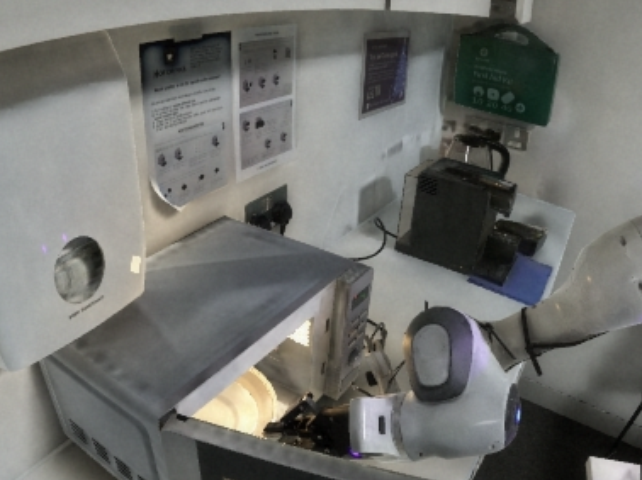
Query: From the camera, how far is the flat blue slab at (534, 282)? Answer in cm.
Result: 131.3
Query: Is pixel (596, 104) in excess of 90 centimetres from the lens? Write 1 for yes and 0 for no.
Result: 1
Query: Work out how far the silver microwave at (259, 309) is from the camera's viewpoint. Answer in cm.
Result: 69.5
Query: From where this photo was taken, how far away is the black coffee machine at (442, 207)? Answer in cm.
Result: 128.9
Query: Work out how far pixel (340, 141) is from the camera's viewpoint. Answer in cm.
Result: 128.7
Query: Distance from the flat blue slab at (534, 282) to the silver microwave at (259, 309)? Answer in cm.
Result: 89.8
